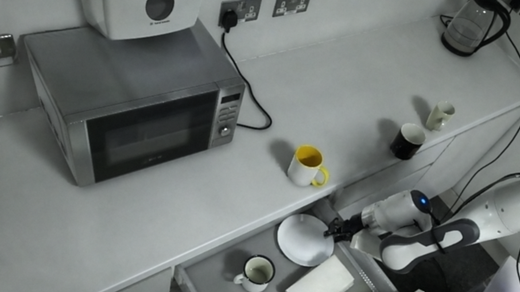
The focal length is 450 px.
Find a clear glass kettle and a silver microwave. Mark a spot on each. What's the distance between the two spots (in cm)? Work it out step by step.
Clear glass kettle: at (476, 28), depth ≈ 186.1 cm
Silver microwave: at (112, 83), depth ≈ 101.4 cm
Difference across the image ≈ 125.5 cm
Depth difference = 186.1 - 101.4 = 84.7 cm
Total distance = sqrt(difference across the image^2 + depth difference^2) = sqrt(125.5^2 + 84.7^2) = 151.4 cm
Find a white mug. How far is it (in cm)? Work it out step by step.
Location: (305, 173)
Edge pixels: (307, 185), (309, 145)
Apparent size = sqrt((309 - 307)^2 + (185 - 145)^2) = 40 px
Actual size ≈ 11.7 cm
Depth = focal length * actual size / apparent size = 450 * 11.7 / 40 = 131.6 cm
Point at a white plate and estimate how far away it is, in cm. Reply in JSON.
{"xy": [309, 252], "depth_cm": 143.0}
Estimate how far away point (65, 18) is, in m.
1.071
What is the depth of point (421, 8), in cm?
198.2
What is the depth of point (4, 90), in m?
1.130
